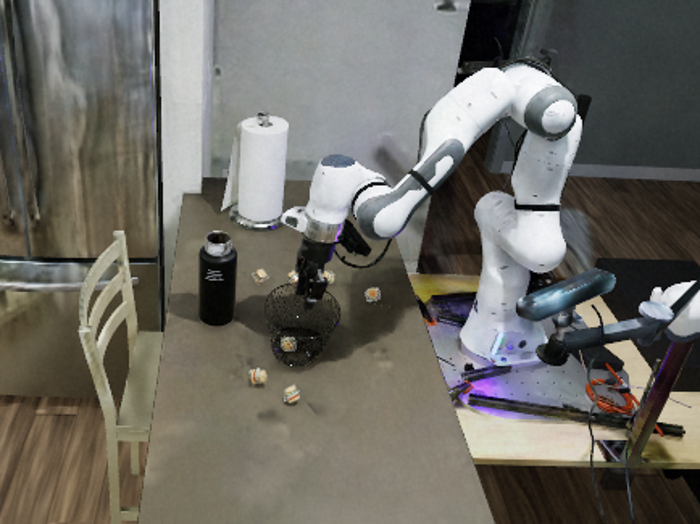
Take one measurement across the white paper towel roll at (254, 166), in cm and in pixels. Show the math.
Physical size ≈ 16.8 cm
Opposite edges: (230, 162), (285, 172)
Apparent size = √((285 − 230)² + (172 − 162)²) = 56 px
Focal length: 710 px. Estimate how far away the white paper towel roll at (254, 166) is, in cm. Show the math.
Depth = focal length × physical size ÷ apparent size = 710 × 16.8 ÷ 56 = 213.0 cm
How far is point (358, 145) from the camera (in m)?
2.967
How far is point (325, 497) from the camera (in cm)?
131.1
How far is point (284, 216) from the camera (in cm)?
152.8
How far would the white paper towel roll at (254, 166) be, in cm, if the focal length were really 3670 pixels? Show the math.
Depth = focal length × physical size ÷ apparent size = 3670 × 16.8 ÷ 56 = 1101.0 cm
